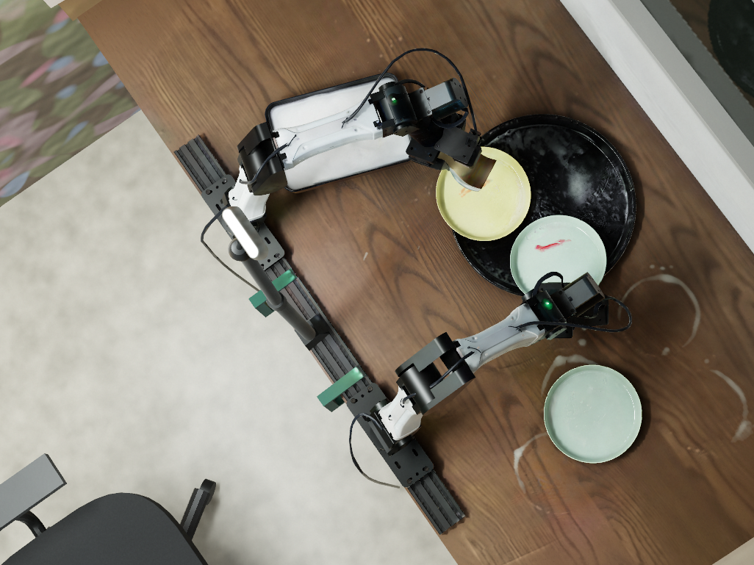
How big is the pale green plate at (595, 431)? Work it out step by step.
Real span ≈ 18.5 cm
Opposite edges: (543, 414), (642, 414)
Span in the image = 642 - 543 = 99 px
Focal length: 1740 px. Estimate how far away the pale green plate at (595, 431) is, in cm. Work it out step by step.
Depth = focal length * real span / span in the image = 1740 * 18.5 / 99 = 325.2 cm
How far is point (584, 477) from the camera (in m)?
3.263
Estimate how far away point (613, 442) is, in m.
3.269
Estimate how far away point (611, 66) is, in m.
3.410
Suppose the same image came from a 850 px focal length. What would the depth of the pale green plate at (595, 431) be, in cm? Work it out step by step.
Depth = focal length * real span / span in the image = 850 * 18.5 / 99 = 158.8 cm
